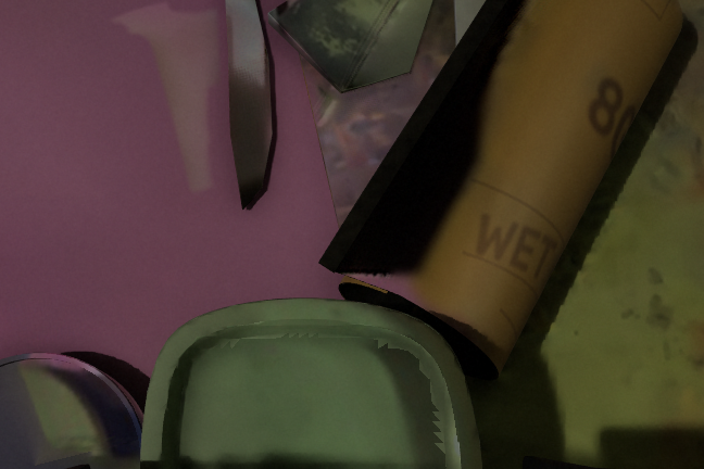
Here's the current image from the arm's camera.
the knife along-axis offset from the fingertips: 0.11 m
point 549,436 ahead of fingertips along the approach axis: 0.08 m
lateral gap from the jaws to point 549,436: right by 0.08 m
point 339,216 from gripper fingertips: 0.11 m
